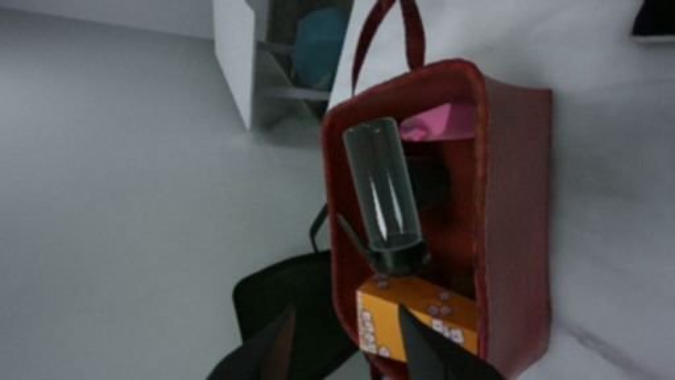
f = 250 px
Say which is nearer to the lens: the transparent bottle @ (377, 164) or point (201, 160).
the transparent bottle @ (377, 164)
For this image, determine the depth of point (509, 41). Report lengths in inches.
12.0 in
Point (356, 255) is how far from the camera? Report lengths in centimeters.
44.1 cm
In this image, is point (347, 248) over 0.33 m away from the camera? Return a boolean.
true
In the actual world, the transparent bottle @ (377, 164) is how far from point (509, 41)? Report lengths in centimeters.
22.1 cm
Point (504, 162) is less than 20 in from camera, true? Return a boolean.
true
